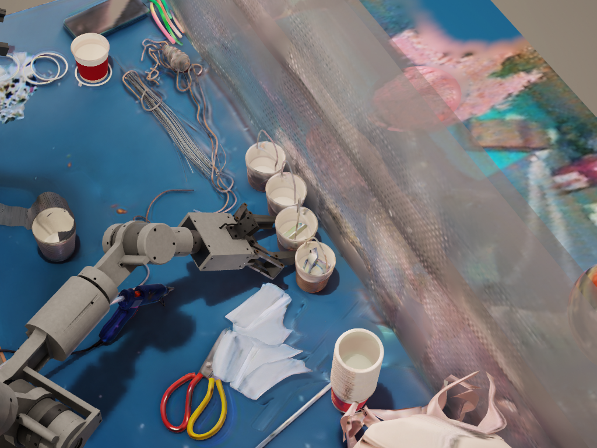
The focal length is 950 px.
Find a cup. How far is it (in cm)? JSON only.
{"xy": [97, 49], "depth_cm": 187.0}
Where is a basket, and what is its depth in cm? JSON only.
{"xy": [284, 196], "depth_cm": 174.8}
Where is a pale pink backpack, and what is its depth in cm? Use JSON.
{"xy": [397, 427], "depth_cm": 128.1}
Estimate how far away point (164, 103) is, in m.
1.850
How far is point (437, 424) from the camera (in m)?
1.269
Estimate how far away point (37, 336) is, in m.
1.255
